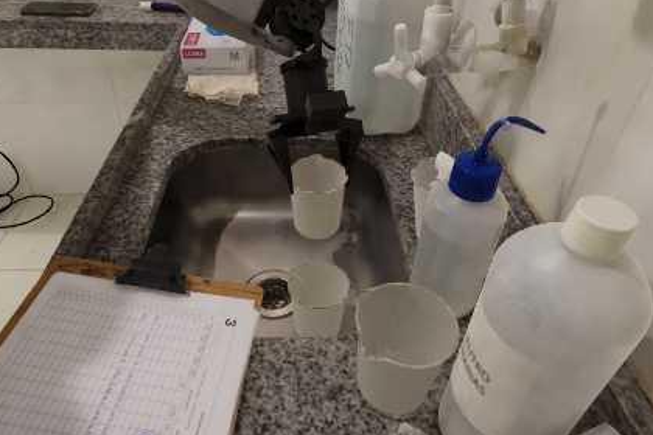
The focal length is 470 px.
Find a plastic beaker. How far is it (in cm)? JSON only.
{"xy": [411, 356], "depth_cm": 44.2}
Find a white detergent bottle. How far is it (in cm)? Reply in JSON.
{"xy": [563, 333], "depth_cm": 24.6}
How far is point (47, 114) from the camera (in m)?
1.794
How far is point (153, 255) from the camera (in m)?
0.491
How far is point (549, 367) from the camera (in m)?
0.262
